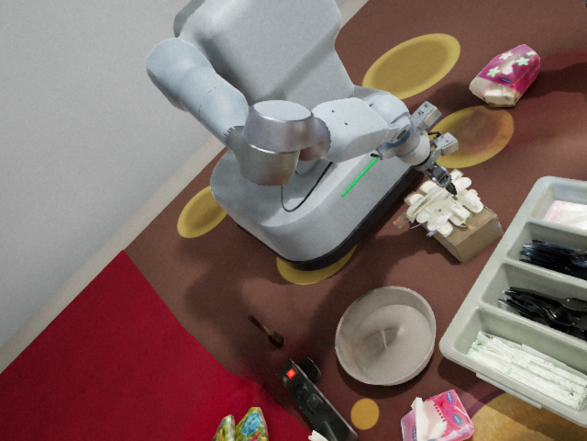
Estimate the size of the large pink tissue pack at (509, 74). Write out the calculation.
Actual size ≈ 21.0 cm
Edge pixels: (485, 101), (533, 49)
Apparent size = √((533 - 485)² + (101 - 49)²) = 71 px
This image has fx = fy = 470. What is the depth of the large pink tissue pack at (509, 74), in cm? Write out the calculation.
Distance = focal length × actual size / apparent size = 470 × 21.0 / 71 = 139.0 cm
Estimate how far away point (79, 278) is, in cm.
218.8
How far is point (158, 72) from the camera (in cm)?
87.3
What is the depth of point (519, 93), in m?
1.44
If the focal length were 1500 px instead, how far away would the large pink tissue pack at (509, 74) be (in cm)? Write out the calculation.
Distance = focal length × actual size / apparent size = 1500 × 21.0 / 71 = 443.7 cm
